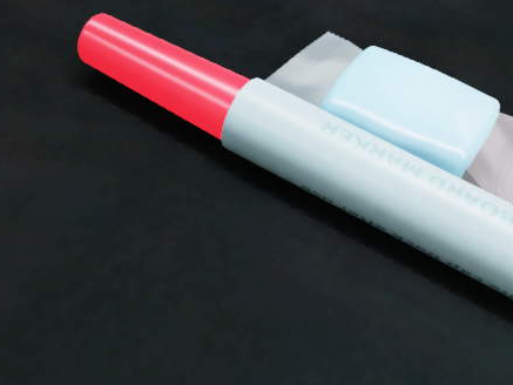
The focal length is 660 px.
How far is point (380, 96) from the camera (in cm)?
15.9
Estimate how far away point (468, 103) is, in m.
0.166
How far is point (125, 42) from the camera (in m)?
0.149
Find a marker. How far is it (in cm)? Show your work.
Pixel: (338, 164)
Edge pixels: (443, 262), (480, 189)
Apparent size = sqrt((480 - 443)^2 + (262 - 189)^2) = 82 px
Actual size: about 1.7 cm
Depth = focal length * actual size / apparent size = 660 * 1.7 / 82 = 13.7 cm
